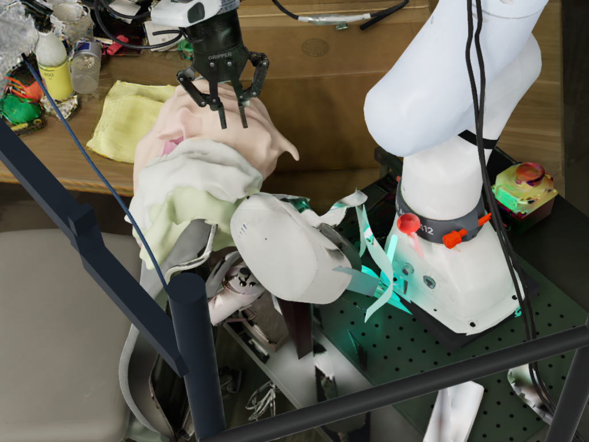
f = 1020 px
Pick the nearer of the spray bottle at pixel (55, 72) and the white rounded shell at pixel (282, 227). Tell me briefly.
The white rounded shell, it seems.
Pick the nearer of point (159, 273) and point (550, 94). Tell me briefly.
Point (159, 273), it seems.
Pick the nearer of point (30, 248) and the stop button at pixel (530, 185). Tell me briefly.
The stop button at pixel (530, 185), it seems.
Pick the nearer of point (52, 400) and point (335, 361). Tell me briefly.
Point (335, 361), it seems.
